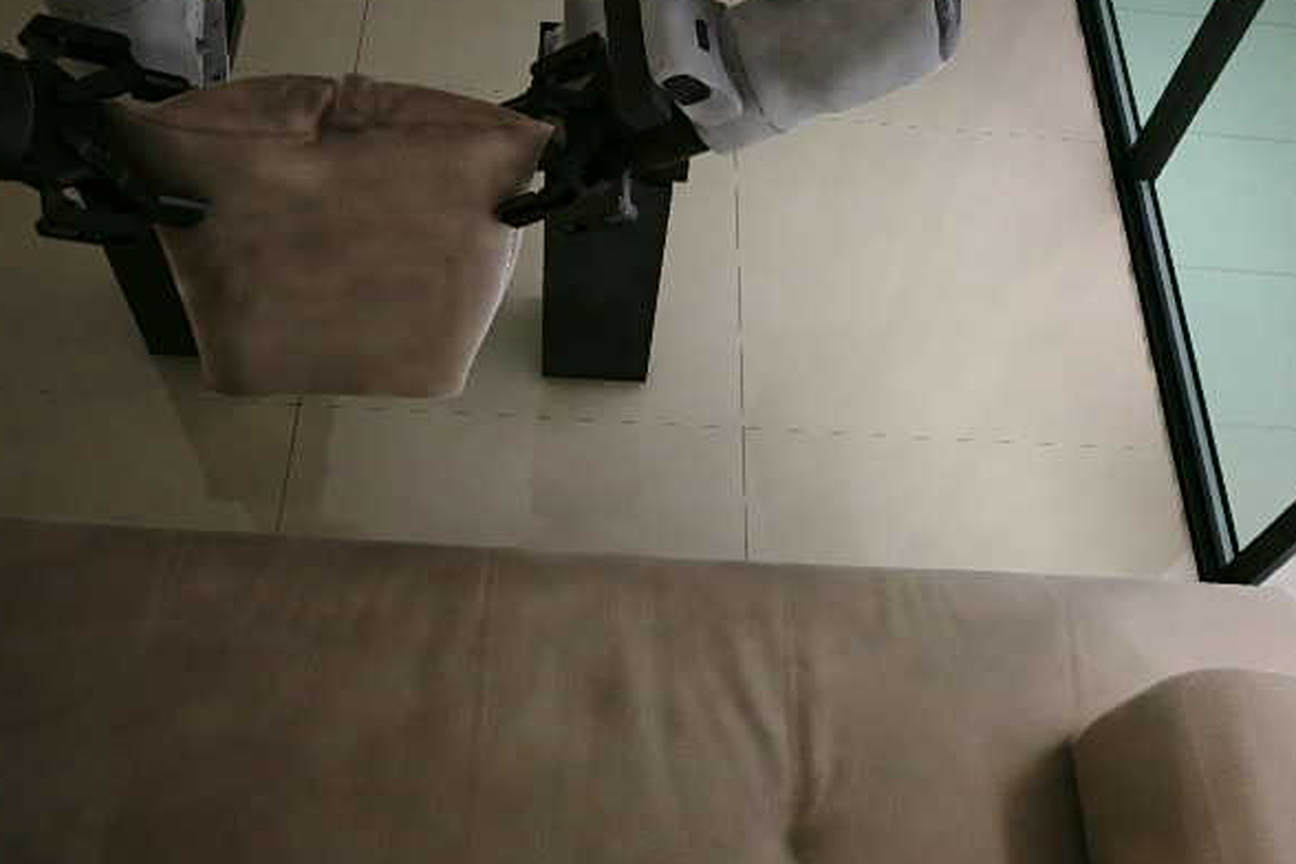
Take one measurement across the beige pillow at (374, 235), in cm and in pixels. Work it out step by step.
Physical size ≈ 24.9 cm
Edges: (158, 235), (522, 235)
Size in pixels = 522 - 158 = 364 px
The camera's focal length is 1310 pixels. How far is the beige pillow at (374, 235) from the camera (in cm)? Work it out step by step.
Distance from the camera = focal length * physical size / size in pixels = 1310 * 24.9 / 364 = 89.6 cm
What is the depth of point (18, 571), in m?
1.138
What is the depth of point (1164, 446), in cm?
185.5
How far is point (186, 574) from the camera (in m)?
1.161
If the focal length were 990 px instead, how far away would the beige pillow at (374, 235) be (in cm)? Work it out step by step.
Distance from the camera = focal length * physical size / size in pixels = 990 * 24.9 / 364 = 67.7 cm
